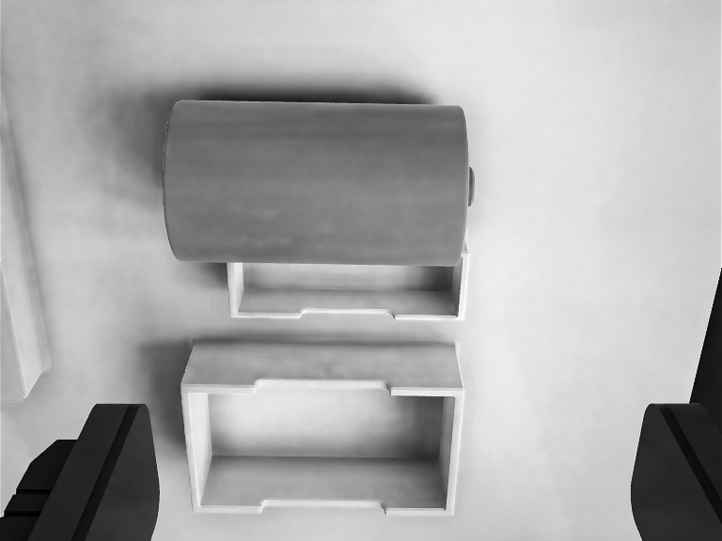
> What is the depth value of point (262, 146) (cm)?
roughly 15.5 centimetres
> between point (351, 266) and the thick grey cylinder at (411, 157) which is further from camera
point (351, 266)
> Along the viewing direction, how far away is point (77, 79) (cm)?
roughly 17.8 centimetres
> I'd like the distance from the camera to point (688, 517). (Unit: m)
roughly 0.107 metres
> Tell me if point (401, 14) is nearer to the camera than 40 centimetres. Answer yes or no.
yes
